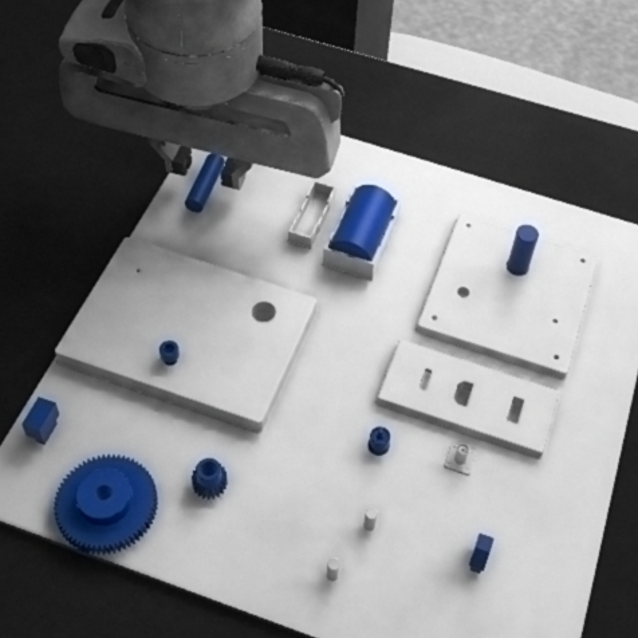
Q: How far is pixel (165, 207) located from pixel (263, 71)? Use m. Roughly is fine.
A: 0.16m
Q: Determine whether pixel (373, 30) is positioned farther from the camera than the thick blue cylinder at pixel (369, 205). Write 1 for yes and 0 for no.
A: 1
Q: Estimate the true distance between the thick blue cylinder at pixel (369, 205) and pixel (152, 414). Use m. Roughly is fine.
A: 0.22m
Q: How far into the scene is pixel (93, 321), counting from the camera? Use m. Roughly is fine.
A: 0.77m
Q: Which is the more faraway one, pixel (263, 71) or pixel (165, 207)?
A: Pixel (165, 207)
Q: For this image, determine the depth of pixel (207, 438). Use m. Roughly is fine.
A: 0.74m
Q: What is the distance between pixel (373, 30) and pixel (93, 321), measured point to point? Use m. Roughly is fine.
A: 0.73m
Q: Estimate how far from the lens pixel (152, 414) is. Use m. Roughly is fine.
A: 0.75m
